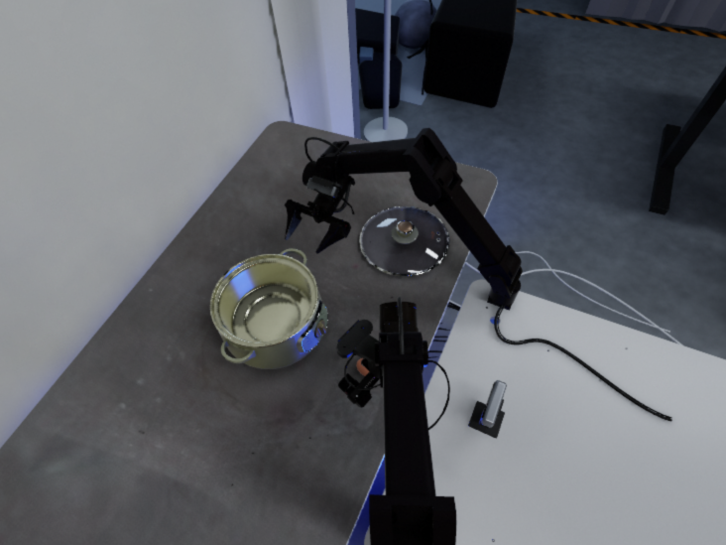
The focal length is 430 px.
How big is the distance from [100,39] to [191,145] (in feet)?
1.154

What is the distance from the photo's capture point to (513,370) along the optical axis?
971 mm

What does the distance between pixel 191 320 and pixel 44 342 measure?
1.070 ft

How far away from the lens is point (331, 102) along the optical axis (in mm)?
1920

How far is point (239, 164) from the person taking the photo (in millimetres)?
1401

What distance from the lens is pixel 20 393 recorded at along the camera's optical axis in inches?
35.56

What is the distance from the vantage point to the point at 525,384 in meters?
0.952

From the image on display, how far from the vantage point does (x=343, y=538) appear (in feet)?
2.562

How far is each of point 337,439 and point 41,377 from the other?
711 millimetres

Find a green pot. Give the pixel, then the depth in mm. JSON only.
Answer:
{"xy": [286, 314], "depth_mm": 1020}

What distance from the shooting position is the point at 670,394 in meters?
0.934

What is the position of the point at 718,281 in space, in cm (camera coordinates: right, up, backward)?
(152.2, -4.9, -198.6)

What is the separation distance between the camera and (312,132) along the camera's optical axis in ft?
4.846

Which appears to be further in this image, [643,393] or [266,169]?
[266,169]

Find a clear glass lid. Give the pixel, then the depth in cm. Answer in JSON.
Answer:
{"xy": [403, 235], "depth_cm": 114.1}

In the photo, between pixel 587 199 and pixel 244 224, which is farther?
pixel 587 199

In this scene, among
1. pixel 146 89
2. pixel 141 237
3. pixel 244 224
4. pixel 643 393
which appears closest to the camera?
pixel 643 393

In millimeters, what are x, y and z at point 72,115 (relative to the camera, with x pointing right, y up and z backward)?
(-589, 314, -855)

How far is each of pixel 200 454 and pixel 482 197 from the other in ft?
3.262
